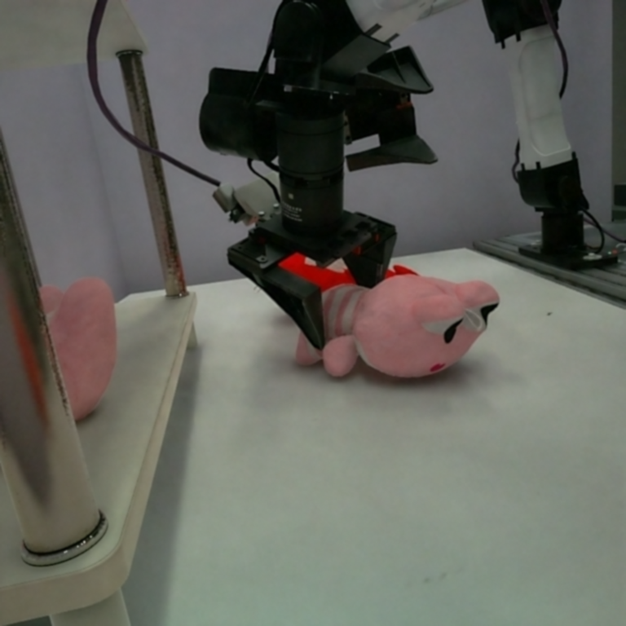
Could you check if the spot at pixel [19, 332] is closer to the camera than 0.3 m?
a: No
b: Yes
=> b
For this image, determine the depth of the pink stuffed toy at [405, 307].
a: 0.421 m
b: 1.521 m
c: 0.222 m
d: 0.800 m
=> a
Can you see whether the spot at pixel [253, 468] or the spot at pixel [428, 233] is farther from the camera?
a: the spot at pixel [253, 468]
b: the spot at pixel [428, 233]
=> b
Compute the depth of the spot at pixel [332, 450] in camera coordinates.
a: 0.359 m
b: 0.138 m
c: 0.086 m
d: 0.223 m
=> a
How do the spot at pixel [117, 372] and the spot at pixel [41, 174] compare, which is closer to the camera?
a: the spot at pixel [117, 372]
b: the spot at pixel [41, 174]
=> a
i need the depth for the spot at pixel [275, 239]
a: 0.483 m
b: 0.263 m
c: 0.143 m
=> a
Please give distance of the pink stuffed toy at [405, 307] from the spot at pixel [19, 332].
a: 0.631 m
b: 0.305 m
=> b
